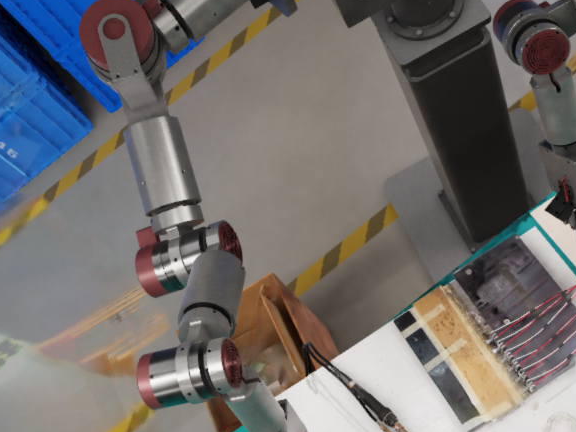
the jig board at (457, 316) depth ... 135cm
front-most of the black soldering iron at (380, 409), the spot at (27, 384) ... the black soldering iron at (380, 409)
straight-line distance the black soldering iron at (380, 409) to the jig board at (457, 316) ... 18cm
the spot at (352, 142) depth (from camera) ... 246cm
